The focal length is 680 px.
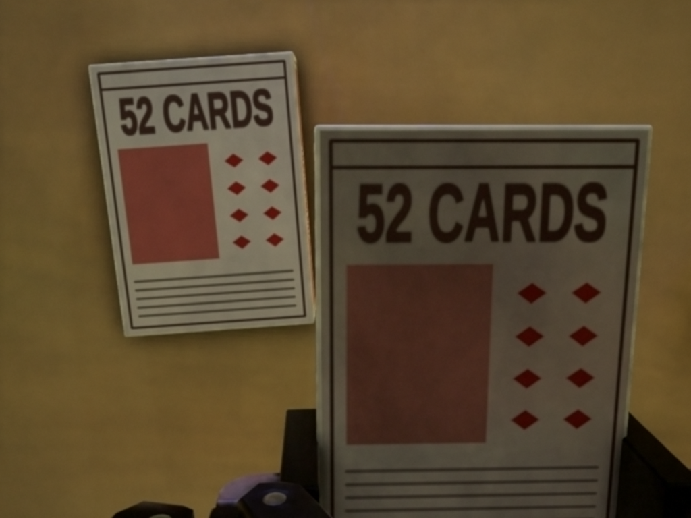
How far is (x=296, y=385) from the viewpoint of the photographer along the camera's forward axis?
0.844ft

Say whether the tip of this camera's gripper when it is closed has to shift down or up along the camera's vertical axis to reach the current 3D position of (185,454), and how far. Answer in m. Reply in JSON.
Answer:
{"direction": "down", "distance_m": 0.031}

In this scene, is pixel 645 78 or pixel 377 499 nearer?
pixel 377 499

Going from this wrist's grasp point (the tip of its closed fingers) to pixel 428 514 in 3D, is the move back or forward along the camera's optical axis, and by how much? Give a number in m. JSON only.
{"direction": "back", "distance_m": 0.023}

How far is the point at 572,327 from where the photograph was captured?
0.138 m

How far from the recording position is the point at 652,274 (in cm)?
25.2

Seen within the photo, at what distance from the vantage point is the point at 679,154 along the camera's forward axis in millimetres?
244

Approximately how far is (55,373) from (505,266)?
0.188m

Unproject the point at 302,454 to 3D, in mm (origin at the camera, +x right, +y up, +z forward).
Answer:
(-8, -39, 135)

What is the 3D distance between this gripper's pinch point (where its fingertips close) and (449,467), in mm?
25

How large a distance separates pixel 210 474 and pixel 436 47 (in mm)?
179

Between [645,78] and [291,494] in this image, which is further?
[645,78]

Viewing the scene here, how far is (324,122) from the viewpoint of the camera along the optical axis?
9.41 inches

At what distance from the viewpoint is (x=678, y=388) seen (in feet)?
0.856

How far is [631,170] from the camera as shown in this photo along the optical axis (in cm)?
13.2

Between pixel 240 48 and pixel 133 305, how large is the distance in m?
0.095

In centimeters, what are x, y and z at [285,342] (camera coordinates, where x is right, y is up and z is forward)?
(-2.2, -3.1, 25.4)

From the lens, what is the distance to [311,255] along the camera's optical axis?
9.69 inches

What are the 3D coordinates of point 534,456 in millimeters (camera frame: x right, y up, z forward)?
(40, -42, 143)

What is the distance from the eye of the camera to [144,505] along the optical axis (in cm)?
11.3

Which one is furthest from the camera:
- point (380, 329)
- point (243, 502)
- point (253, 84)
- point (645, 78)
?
point (645, 78)

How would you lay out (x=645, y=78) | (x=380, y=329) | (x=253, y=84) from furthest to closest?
(x=645, y=78) → (x=253, y=84) → (x=380, y=329)

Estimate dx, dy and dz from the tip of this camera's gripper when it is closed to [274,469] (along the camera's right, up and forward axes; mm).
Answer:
(-53, -37, 96)

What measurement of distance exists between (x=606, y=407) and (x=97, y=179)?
0.183 meters

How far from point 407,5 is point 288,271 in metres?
0.099

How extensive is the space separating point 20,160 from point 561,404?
197mm

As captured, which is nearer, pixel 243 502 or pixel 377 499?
pixel 243 502
